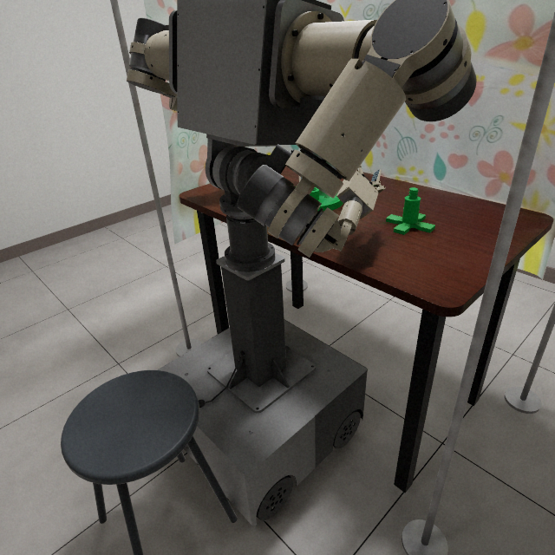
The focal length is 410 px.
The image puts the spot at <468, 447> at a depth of 54.6 inches.
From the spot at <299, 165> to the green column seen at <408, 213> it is 25.1 inches.
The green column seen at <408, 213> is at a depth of 44.4 inches.
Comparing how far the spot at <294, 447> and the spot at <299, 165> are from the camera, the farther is the spot at <294, 447>.
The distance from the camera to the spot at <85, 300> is 89.5 inches.
